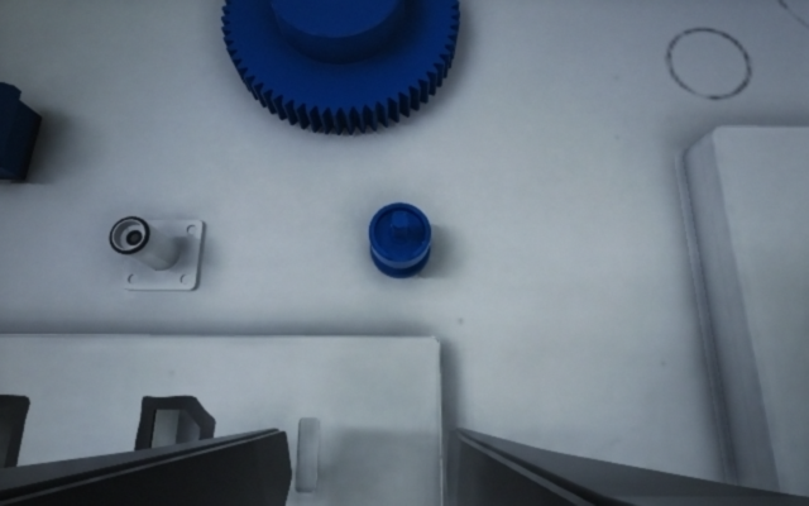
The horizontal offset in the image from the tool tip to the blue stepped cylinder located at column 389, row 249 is 0.3 cm right.
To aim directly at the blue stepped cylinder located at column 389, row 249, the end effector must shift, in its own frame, up.
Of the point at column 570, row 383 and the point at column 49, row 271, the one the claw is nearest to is the point at column 570, row 383.
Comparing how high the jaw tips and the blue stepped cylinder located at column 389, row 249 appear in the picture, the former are lower.
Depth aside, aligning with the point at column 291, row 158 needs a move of 2.3 cm left and 3.7 cm up.
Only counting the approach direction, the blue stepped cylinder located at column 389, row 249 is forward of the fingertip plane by 3.2 cm.
